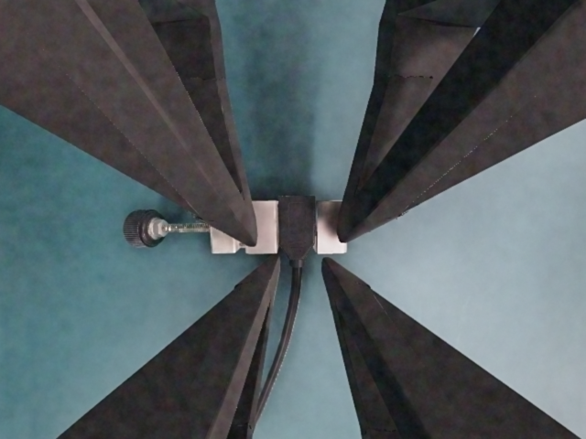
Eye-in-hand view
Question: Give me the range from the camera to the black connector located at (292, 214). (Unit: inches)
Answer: About 3.5 in from the camera.

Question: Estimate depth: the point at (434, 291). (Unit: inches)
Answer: The point at (434, 291) sits about 4.5 in away.

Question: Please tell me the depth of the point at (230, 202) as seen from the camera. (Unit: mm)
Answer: It's roughly 56 mm from the lens.

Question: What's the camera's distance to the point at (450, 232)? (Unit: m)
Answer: The camera is 0.112 m from the point at (450, 232).

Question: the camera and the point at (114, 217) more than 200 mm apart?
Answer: Nope

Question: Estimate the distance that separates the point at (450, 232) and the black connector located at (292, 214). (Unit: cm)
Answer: Just about 9.4 cm.

